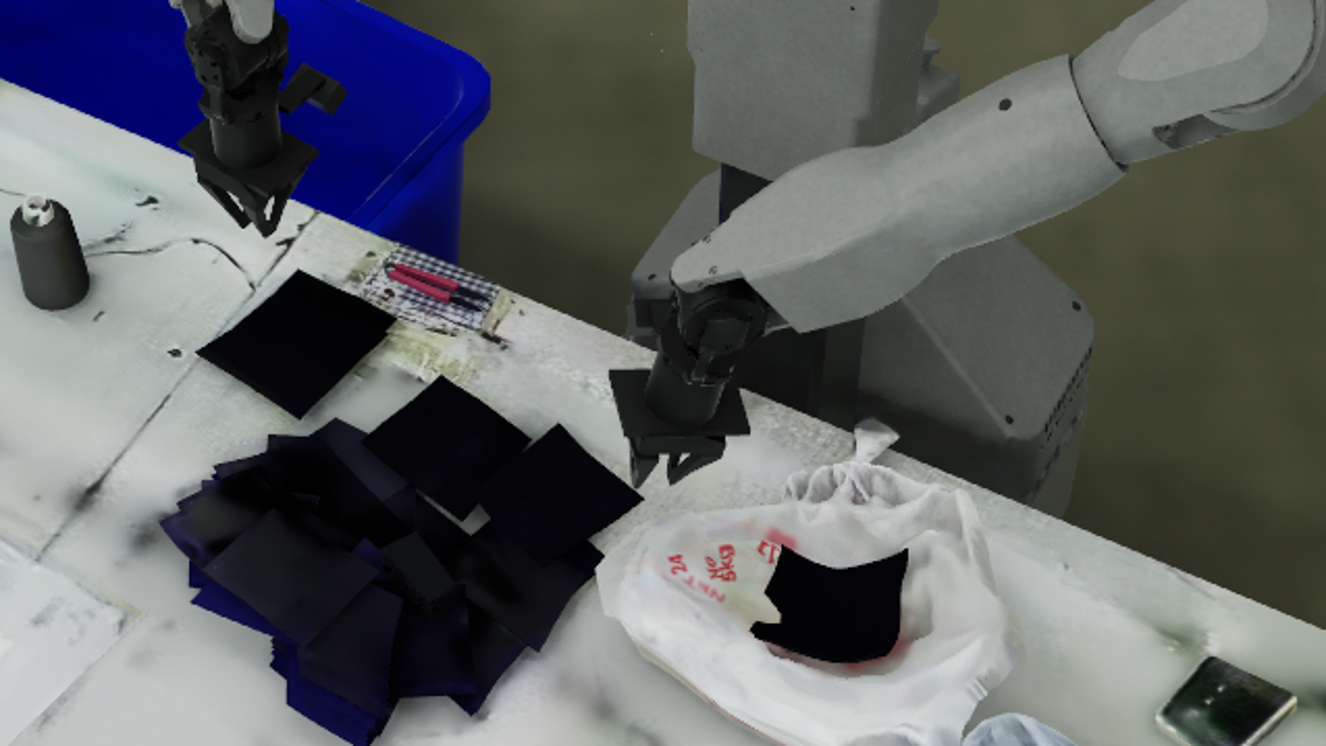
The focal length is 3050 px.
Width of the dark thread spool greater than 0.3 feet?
No.

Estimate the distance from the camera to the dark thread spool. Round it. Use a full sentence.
Looking through the camera, the dark thread spool is about 9 feet away.

